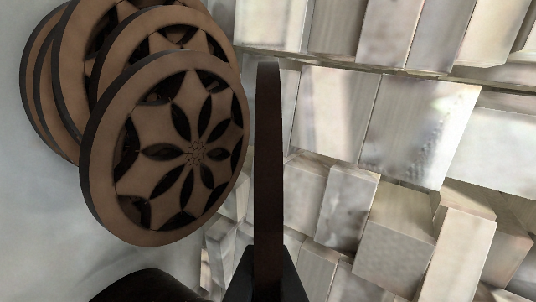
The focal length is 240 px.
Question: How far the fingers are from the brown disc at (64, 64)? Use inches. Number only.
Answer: 5.4

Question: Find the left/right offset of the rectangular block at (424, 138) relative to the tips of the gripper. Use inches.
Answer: right by 4.7

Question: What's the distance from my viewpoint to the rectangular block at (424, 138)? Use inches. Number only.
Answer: 7.3

